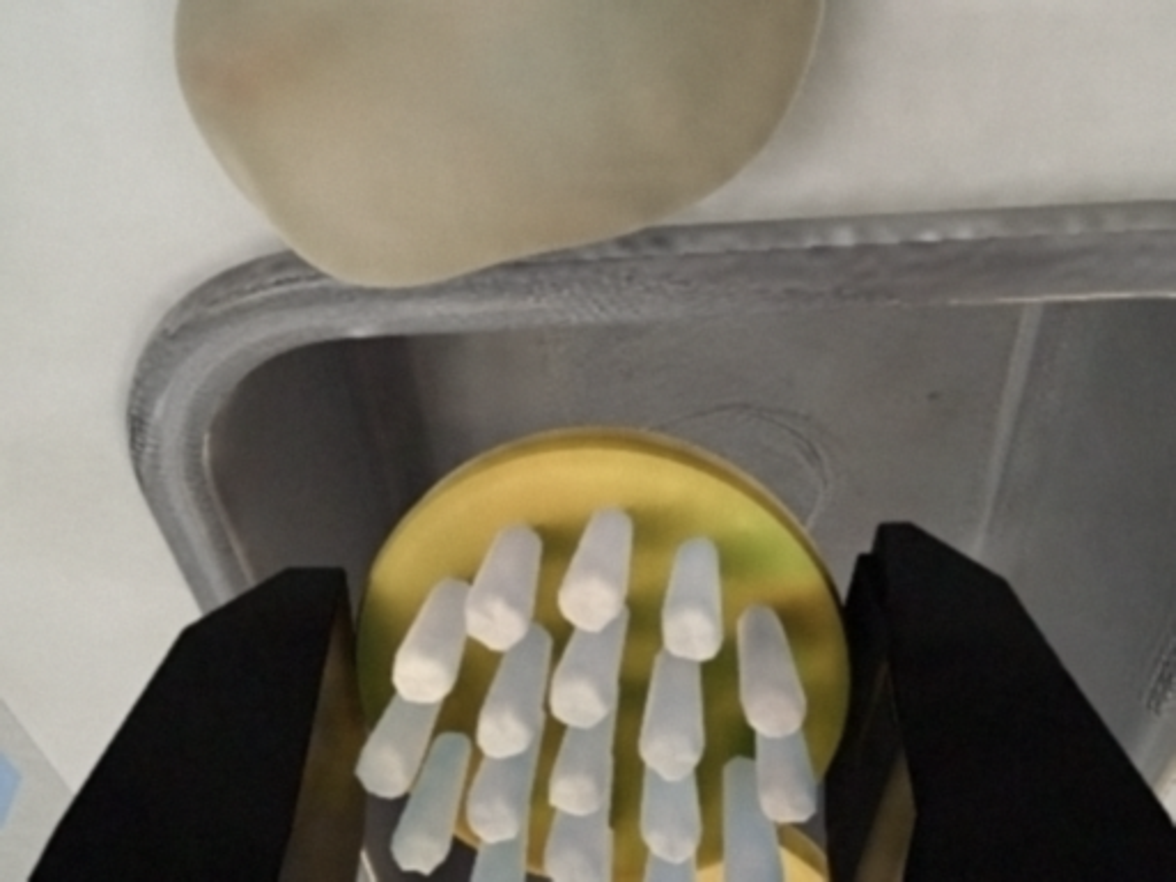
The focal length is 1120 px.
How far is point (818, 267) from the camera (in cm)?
13.8
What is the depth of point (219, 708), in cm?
7.8
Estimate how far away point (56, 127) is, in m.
0.131
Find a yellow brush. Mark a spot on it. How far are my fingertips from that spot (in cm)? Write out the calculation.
Where the fingertips would meet: pixel (598, 586), depth ≈ 9.5 cm
Yellow brush: pixel (598, 600), depth ≈ 7.2 cm
Ahead = object depth - fingertip depth = 7.2 - 9.5 = -2.3 cm
Right of the fingertips ≈ 0.0 cm
Down from the fingertips ≈ -0.2 cm
Straight-line distance = √(ahead² + right² + down²) = √((-2.3)² + 0.0² + (-0.2)²) = 2.3 cm
